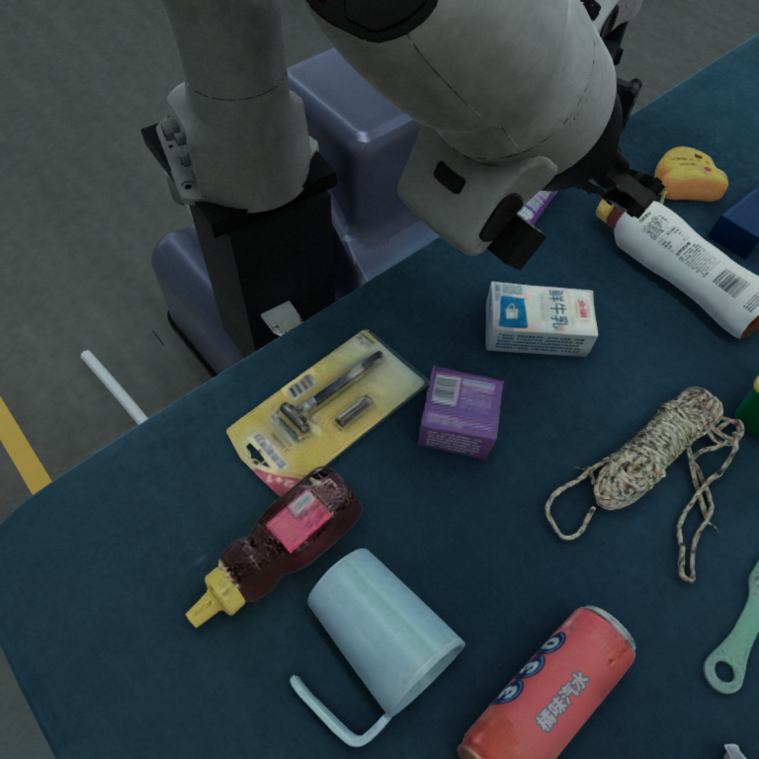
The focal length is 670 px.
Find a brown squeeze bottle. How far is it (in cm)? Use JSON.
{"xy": [318, 524], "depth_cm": 55.7}
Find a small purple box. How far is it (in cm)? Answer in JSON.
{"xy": [457, 424], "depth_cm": 61.8}
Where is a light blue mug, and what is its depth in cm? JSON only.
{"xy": [370, 610], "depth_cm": 50.3}
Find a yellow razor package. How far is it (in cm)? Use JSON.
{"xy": [362, 377], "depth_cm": 69.2}
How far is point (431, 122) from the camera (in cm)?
29.7
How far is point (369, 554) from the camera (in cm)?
54.6
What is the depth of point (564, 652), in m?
0.508
